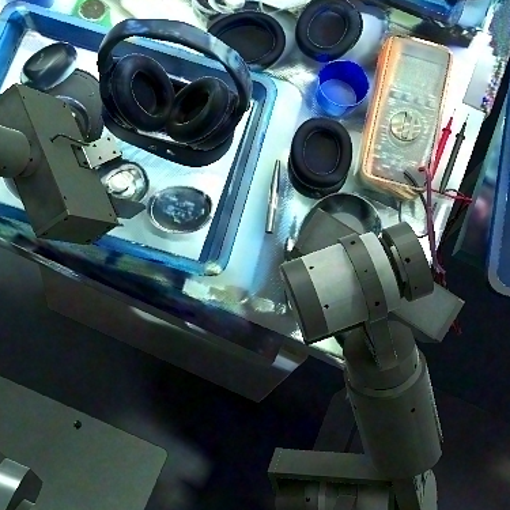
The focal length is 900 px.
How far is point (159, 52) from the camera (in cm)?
108.3
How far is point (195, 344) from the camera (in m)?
1.52
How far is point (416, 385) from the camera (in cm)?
68.7
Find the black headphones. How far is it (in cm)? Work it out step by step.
Position in the image: (135, 95)
Endpoints: (96, 56), (250, 104)
Size in the image = √((250 - 96)² + (104 - 56)²) = 161 px
Real size ≈ 17.2 cm
Distance = focal length × real size / size in the image = 900 × 17.2 / 161 = 96.1 cm
